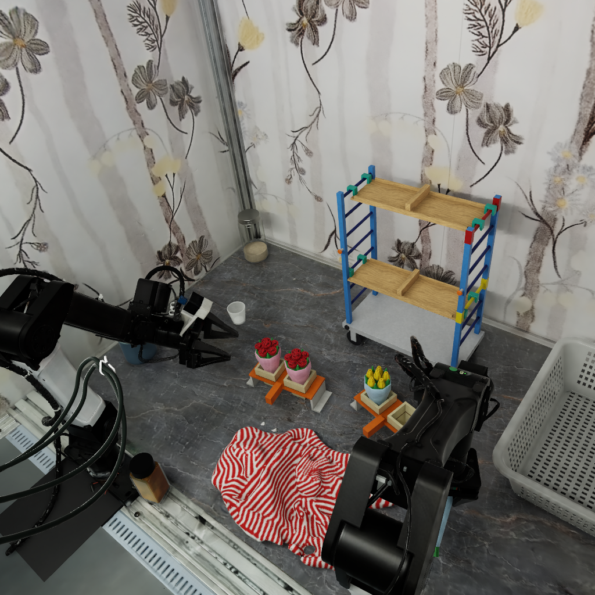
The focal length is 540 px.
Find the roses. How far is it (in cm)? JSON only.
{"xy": [270, 355], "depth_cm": 110.5}
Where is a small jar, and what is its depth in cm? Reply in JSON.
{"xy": [155, 494], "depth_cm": 96.8}
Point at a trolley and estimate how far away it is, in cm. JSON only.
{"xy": [460, 342], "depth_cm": 106.5}
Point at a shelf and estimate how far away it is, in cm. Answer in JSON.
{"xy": [431, 289], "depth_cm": 107.4}
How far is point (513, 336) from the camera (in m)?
1.22
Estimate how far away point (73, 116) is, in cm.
111.0
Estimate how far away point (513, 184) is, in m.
1.08
